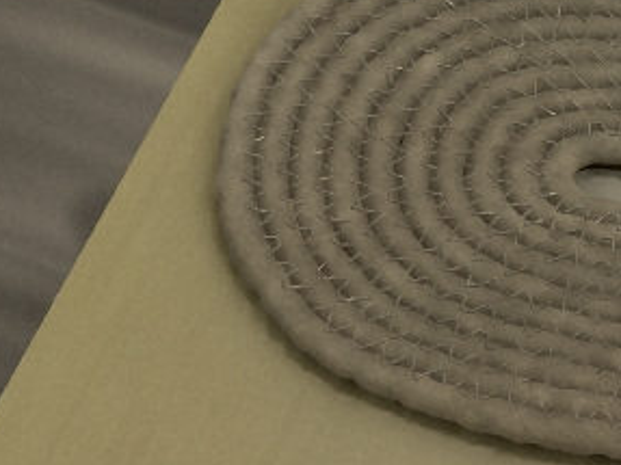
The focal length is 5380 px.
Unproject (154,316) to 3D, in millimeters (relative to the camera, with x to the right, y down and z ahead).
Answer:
(-39, 21, 1334)

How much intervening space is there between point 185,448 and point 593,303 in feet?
0.350

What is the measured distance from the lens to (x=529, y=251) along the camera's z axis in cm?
133.2

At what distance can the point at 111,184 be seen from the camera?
7.379 feet

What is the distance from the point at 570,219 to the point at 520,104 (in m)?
0.036

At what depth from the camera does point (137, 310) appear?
52.57 inches

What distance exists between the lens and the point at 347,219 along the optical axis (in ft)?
4.393

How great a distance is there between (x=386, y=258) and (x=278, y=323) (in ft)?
0.102

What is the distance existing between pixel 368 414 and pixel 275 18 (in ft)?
0.395

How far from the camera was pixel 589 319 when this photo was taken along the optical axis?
132.1 cm

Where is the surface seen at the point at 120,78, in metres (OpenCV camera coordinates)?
(-0.080, -0.065, 2.277)

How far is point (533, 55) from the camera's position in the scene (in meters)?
1.363

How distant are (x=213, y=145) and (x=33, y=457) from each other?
0.326ft

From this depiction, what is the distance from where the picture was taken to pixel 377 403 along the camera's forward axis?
4.325ft

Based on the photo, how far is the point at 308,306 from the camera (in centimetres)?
132.9

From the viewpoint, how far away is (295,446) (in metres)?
1.313

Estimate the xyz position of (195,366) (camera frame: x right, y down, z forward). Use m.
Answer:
(-0.028, 0.033, 1.326)
